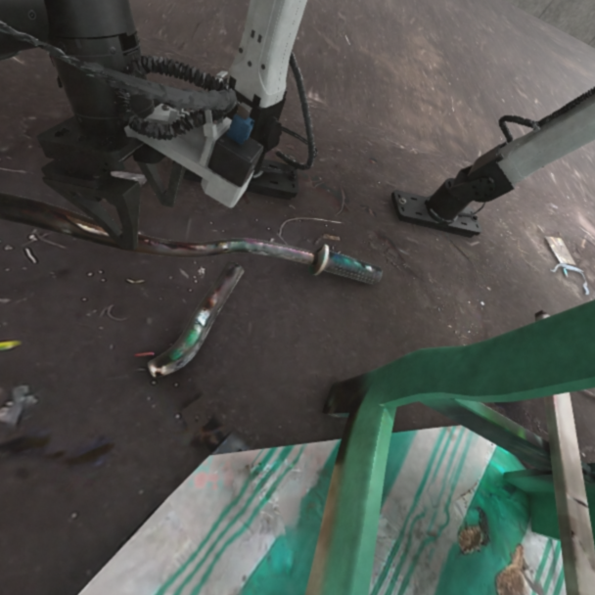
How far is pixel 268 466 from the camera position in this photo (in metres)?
0.39

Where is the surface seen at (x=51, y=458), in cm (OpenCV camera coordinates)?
(-22.7, 14.9, 32.1)

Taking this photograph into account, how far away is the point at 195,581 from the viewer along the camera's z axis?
31.2 centimetres

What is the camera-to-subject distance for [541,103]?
1375 mm

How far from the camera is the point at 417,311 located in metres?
0.58

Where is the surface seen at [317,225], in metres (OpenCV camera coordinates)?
(0.034, -0.122, 0.598)

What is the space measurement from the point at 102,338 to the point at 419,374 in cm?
34.0

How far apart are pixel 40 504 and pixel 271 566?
21.9cm

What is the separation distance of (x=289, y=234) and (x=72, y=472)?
409mm

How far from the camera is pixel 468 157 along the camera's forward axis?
942mm

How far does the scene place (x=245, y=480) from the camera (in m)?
0.37

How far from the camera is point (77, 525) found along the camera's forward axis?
11.84 inches

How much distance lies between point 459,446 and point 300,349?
0.26m

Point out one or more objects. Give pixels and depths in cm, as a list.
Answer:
- flat rectangular card [555,245]: 85.0 cm
- curved brown handlebar [22,205]: 37.0 cm
- green stool [343,548]: 26.9 cm
- long wooden strip [573,552]: 30.1 cm

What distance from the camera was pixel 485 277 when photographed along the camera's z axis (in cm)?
69.7

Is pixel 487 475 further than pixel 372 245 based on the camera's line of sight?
No

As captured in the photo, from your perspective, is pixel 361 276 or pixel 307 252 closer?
pixel 307 252

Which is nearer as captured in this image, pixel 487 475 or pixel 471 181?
pixel 487 475
